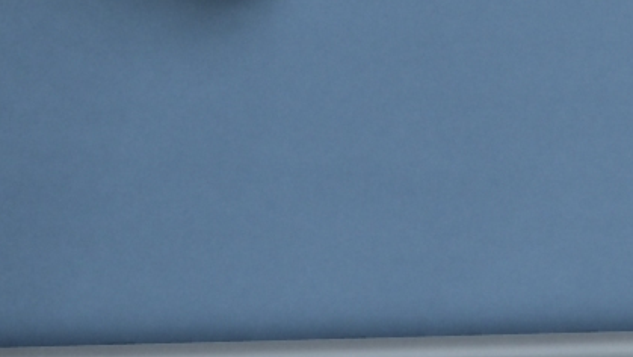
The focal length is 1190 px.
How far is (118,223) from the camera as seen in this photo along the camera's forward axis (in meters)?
0.110

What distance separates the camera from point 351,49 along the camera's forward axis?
4.02 inches

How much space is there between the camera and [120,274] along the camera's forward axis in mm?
114

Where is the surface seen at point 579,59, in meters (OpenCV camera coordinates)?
(0.023, -0.010, 0.106)

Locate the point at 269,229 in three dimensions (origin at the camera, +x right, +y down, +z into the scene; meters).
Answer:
(-0.004, 0.005, 0.113)

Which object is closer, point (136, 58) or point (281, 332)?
point (136, 58)

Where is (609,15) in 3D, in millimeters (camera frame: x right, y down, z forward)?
(25, -14, 104)

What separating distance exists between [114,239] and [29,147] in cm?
1.3

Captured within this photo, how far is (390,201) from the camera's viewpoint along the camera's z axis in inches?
4.45

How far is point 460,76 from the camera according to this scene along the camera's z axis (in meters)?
0.105

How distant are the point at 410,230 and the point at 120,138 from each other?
30 mm

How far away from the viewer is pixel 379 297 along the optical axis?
0.120 metres

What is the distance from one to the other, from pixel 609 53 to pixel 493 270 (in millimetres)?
25

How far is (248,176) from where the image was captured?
109 mm

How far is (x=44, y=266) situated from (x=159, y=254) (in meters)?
0.011

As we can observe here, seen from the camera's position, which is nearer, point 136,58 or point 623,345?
point 136,58

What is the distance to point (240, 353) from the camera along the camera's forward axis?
0.119 meters

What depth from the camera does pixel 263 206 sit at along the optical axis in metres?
0.111
